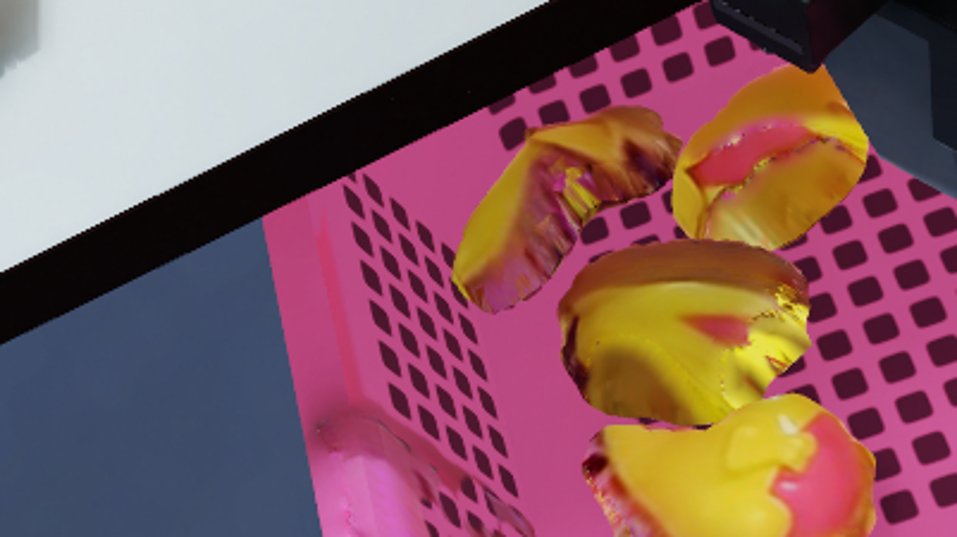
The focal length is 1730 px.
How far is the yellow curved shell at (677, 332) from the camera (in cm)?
46.3
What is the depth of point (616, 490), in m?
0.44
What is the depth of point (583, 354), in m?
0.46
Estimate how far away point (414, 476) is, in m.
0.41
